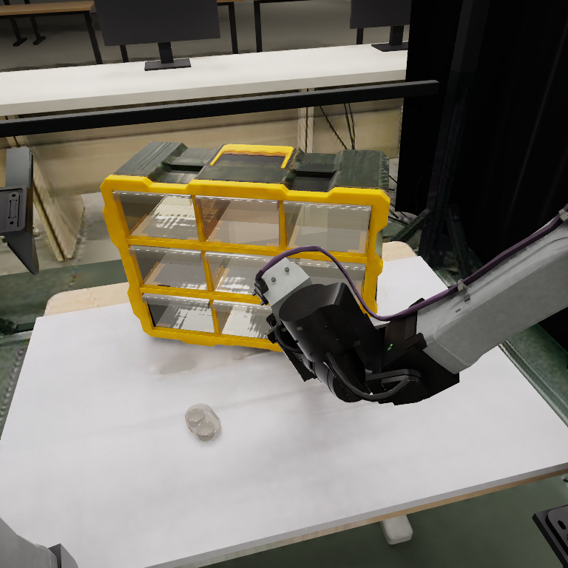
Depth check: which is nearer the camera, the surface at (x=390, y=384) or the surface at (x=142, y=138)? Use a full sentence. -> Of the two, the surface at (x=390, y=384) and the surface at (x=142, y=138), the one nearest the camera is the surface at (x=390, y=384).
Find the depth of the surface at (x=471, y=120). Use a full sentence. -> The camera depth at the surface at (x=471, y=120) is 1.77 m.
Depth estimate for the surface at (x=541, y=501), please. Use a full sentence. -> Relative to the camera, the surface at (x=541, y=501) sits at a depth of 1.20 m.
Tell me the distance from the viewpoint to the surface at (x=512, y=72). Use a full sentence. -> From the viewpoint of this photo, the surface at (x=512, y=72) is 1.55 m away.
